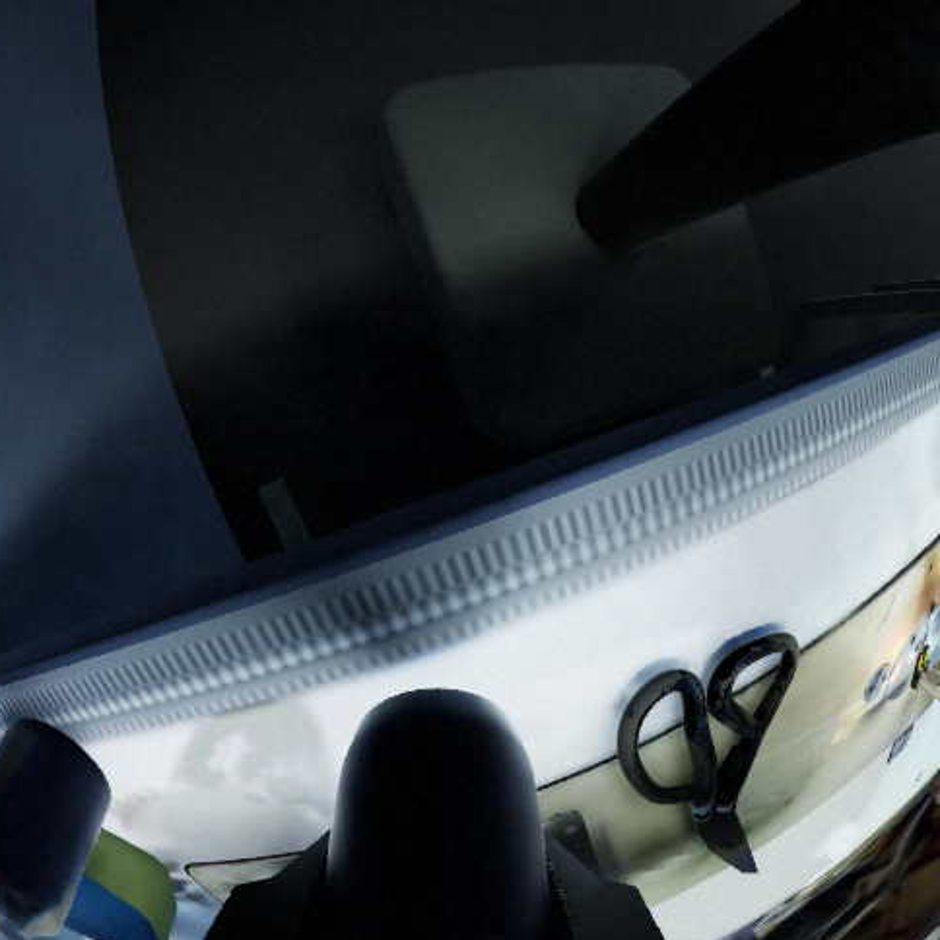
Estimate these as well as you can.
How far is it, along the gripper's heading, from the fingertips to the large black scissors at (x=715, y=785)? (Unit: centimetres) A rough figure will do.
9 centimetres

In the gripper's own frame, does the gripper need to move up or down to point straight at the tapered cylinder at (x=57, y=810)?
Down

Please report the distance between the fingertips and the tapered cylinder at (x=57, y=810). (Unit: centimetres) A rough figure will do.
15 centimetres

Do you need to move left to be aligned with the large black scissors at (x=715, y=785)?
No

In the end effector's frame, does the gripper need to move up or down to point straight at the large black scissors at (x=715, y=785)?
Down

